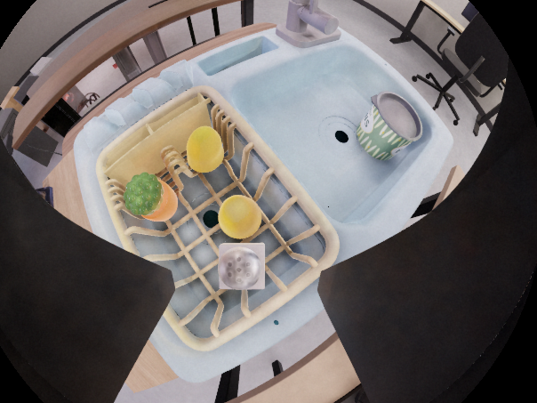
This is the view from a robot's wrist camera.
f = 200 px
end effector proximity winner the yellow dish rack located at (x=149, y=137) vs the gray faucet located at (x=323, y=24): The yellow dish rack
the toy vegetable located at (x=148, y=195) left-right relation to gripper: Left
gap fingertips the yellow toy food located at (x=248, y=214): 7.0 cm
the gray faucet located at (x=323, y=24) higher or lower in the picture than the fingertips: Higher
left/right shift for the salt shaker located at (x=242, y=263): 0.2 cm left
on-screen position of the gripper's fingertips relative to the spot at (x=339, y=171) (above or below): Below
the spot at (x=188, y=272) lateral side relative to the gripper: Left
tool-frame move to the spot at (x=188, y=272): 5.7 cm left / 5.5 cm down / 8.3 cm forward
